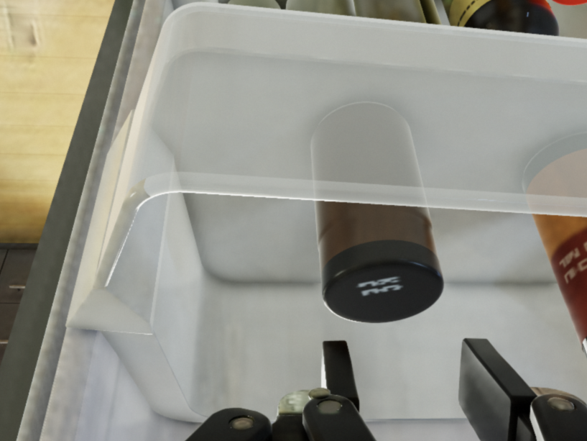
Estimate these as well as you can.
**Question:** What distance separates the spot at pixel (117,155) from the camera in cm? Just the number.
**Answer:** 25.4

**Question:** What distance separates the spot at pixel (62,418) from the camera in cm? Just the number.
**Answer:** 20.1

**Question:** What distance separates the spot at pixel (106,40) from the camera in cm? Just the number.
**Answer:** 42.2

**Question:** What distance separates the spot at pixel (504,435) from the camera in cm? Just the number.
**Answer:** 12.8

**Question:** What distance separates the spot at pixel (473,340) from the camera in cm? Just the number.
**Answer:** 15.6

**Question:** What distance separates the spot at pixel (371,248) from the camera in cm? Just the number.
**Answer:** 20.4

